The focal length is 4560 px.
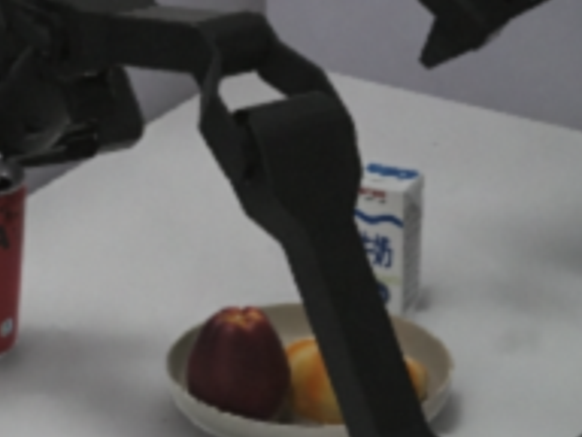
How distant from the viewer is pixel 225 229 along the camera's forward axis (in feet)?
11.740

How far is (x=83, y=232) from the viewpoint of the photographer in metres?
3.570

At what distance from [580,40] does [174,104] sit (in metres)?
0.344

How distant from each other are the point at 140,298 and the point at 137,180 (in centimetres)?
22.6

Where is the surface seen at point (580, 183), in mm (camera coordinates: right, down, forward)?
(232, -28, 3668)

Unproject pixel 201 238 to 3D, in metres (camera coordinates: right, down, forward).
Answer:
(-0.070, 0.015, 3.562)

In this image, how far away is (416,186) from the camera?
134.04 inches

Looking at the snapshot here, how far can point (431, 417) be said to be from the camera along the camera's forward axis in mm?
3242

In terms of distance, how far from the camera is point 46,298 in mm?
3456

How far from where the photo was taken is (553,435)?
10.678 feet

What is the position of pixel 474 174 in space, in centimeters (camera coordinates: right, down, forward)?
(14.8, -3.5, 368.3)

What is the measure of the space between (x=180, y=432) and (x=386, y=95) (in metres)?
0.655

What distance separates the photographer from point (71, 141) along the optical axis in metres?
3.271

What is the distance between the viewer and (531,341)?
133.74 inches

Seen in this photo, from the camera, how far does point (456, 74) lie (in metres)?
3.821
